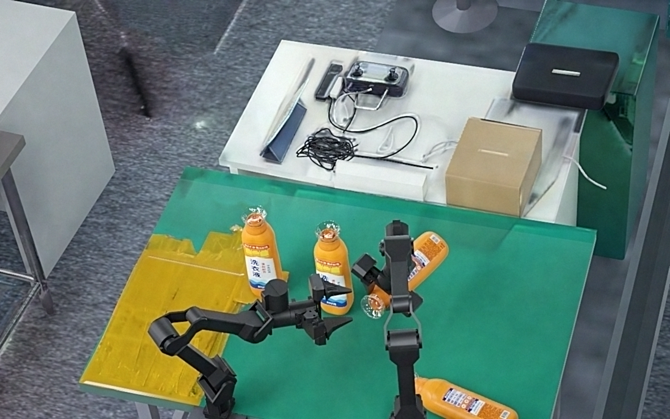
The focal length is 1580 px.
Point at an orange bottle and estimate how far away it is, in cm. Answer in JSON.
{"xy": [255, 247], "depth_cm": 404.5}
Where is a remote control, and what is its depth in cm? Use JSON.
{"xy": [363, 70], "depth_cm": 474.4}
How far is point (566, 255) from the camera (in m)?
4.208
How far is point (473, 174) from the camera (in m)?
4.287
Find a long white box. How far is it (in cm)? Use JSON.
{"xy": [417, 193], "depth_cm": 438.8}
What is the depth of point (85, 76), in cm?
528.5
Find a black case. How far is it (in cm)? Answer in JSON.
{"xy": [589, 73], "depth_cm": 463.6}
